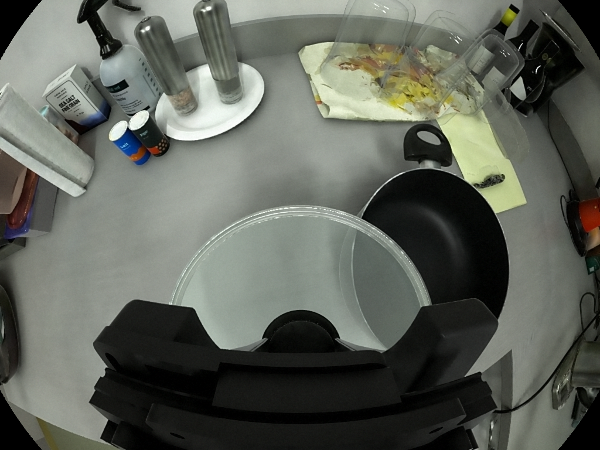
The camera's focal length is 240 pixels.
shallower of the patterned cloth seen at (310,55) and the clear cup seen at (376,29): The clear cup.
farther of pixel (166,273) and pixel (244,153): Pixel (244,153).
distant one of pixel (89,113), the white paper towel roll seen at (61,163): Pixel (89,113).
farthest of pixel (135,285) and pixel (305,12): Pixel (305,12).
